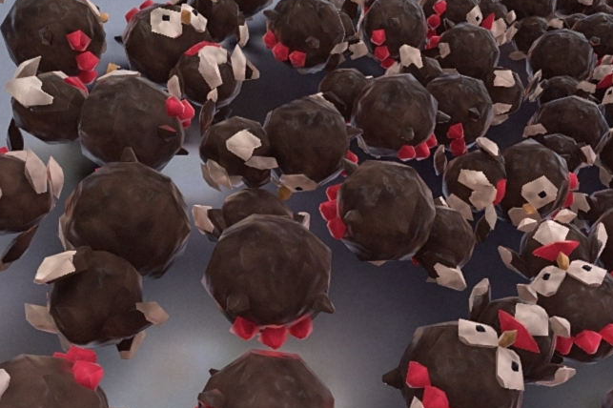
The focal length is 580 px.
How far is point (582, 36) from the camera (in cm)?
20.1
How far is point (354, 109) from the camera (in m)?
0.149
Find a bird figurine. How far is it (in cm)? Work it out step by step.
Pixel: (116, 117)
Edges: (90, 160), (103, 75)
Apparent size = √((103 − 90)² + (160 − 75)²) = 86 px
Actual size ≈ 1.8 cm
Depth = focal length × actual size / apparent size = 580 × 1.8 / 86 = 12.1 cm
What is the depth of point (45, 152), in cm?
12.9
